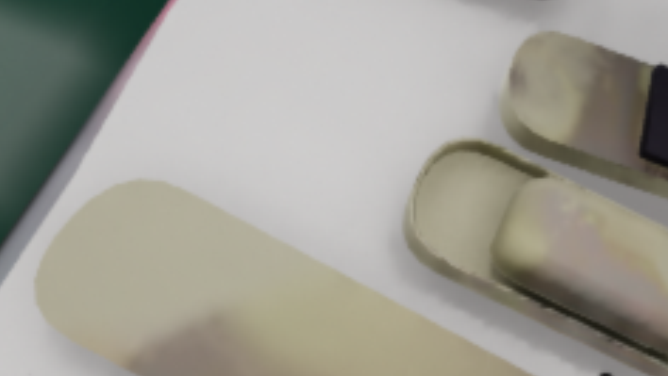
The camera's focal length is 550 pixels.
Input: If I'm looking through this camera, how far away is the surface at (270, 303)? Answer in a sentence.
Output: The camera is 10.7 centimeters from the surface at (270, 303).
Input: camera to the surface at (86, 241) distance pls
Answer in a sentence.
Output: Its depth is about 11.0 centimeters.
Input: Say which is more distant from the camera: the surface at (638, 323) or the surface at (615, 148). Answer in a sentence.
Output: It would be the surface at (615, 148).
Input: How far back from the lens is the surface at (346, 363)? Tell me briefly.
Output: Close to 10.2 centimeters.
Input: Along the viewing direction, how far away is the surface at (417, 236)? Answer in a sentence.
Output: Its depth is about 11.6 centimeters.
